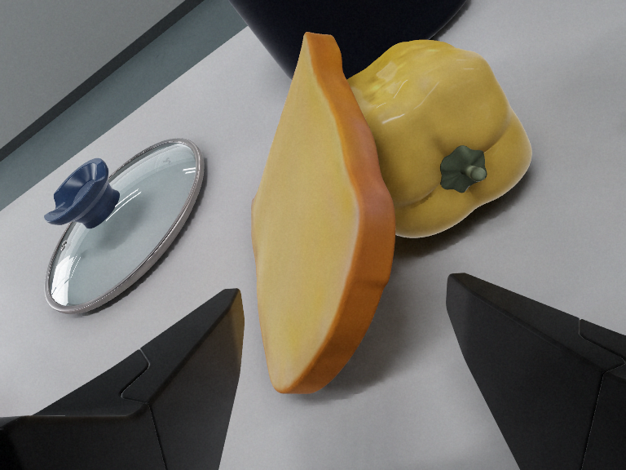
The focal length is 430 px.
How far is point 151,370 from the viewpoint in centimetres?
6.8

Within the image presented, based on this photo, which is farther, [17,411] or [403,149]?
[17,411]

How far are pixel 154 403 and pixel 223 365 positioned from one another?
3.0 cm

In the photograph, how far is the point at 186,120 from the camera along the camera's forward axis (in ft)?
1.382

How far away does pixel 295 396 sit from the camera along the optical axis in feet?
0.604

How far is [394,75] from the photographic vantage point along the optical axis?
0.546 feet

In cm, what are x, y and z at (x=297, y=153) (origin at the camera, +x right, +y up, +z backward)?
(-0.7, 3.4, -17.9)

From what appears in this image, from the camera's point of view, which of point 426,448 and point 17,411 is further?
point 17,411

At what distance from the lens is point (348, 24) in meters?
0.256

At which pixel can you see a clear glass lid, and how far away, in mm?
(155, 181), 332 mm

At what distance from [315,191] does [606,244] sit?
0.344ft

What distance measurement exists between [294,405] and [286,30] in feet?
0.718

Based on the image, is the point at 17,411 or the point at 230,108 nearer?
the point at 17,411

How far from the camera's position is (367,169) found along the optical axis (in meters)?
0.132

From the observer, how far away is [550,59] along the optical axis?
216 millimetres

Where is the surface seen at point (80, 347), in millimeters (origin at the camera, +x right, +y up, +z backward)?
(-159, -76, -294)

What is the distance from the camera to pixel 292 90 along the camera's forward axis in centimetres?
20.5

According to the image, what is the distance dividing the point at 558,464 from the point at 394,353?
101 mm
